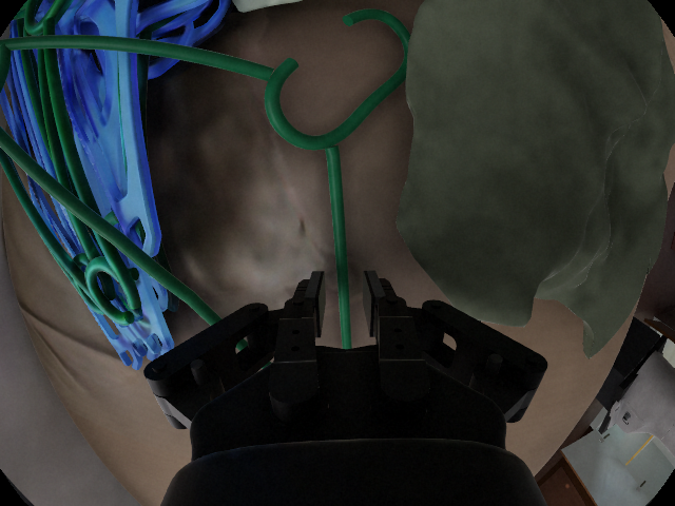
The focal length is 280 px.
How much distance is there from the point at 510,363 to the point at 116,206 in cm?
17.8

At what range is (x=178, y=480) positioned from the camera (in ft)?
0.086

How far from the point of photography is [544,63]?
3.63 inches

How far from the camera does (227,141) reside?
0.147 meters

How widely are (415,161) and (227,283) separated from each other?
0.139 metres

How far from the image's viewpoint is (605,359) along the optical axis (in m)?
0.260

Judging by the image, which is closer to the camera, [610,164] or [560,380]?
[610,164]

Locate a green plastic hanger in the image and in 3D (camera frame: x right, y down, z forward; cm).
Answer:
[303,141], at (-1.6, -5.3, 12.3)

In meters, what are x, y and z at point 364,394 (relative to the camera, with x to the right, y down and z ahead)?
(0.007, 0.037, 0.066)

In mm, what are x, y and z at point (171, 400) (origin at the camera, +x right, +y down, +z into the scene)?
(-51, 45, 66)

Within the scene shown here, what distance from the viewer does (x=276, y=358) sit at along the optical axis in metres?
0.072

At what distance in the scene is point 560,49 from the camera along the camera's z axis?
8.9cm

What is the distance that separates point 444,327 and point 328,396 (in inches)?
2.15

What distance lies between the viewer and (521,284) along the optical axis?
117 mm

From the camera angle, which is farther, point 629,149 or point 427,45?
point 629,149

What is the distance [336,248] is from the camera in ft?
0.508

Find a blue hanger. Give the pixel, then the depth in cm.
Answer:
[139, 171], 9.9 cm

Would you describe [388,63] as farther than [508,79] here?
Yes

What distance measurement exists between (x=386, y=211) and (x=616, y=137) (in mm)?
230
